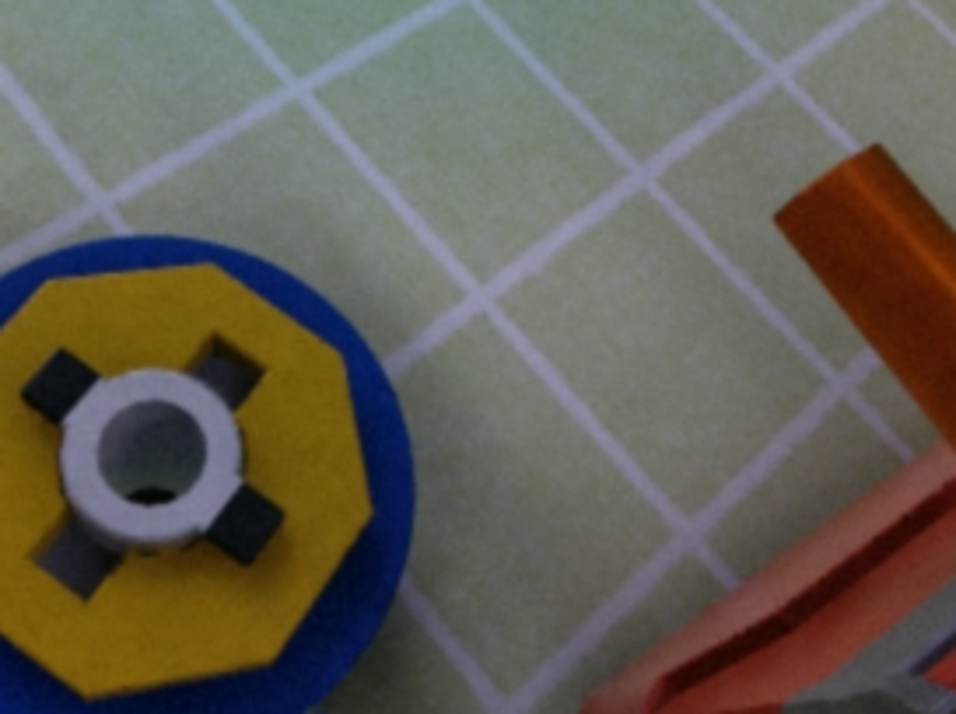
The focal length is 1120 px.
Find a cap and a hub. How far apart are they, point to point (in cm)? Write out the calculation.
Cap: at (316, 460), depth ~ 12.6 cm
Hub: at (162, 428), depth ~ 13.1 cm
Difference across the image ~ 1.8 cm
Depth difference = 13.1 - 12.6 = 0.5 cm
Straight-line distance = sqrt(difference across the image**2 + depth difference**2) = sqrt(1.8**2 + 0.5**2) = 1.9 cm
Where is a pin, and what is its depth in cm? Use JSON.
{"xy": [912, 327], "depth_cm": 10.1}
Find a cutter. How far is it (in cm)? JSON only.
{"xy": [873, 698], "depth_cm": 8.2}
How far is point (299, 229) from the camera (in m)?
0.179
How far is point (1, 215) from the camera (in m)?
0.171
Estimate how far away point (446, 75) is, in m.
0.198
